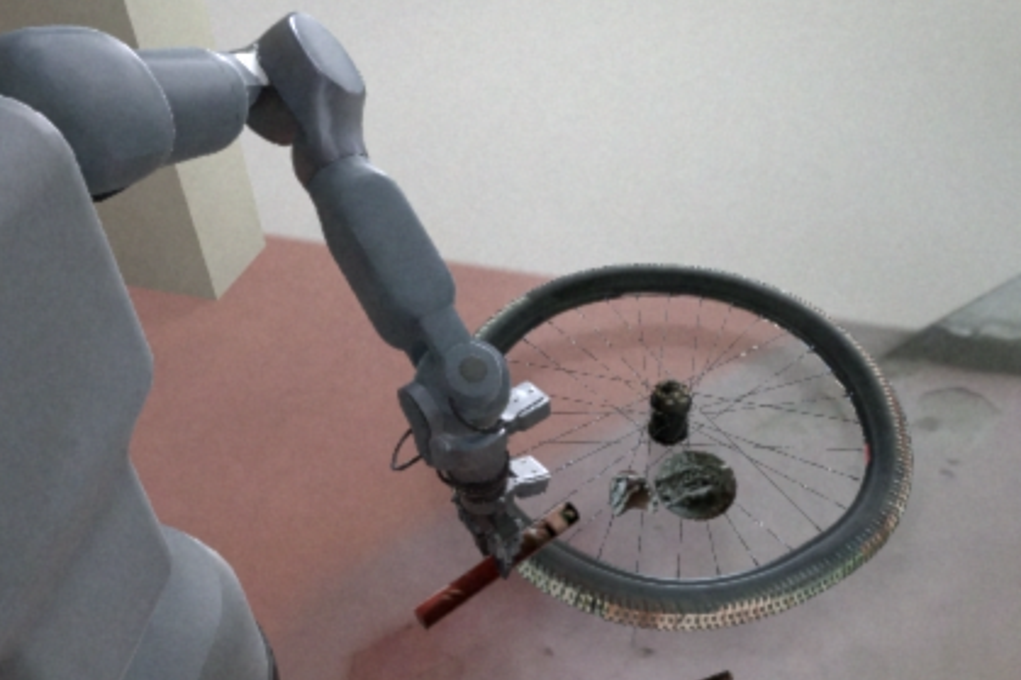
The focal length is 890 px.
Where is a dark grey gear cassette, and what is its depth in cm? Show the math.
Pixel: (698, 481)
Opposite edges: (609, 486), (737, 486)
Apparent size = 737 − 609 = 128 px
Physical size ≈ 18.4 cm
Depth = focal length × physical size ÷ apparent size = 890 × 18.4 ÷ 128 = 127.9 cm
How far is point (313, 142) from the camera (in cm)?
85.4
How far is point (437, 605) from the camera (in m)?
1.026
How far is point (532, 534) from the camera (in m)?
1.086
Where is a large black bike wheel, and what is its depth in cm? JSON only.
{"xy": [676, 603], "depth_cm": 114.5}
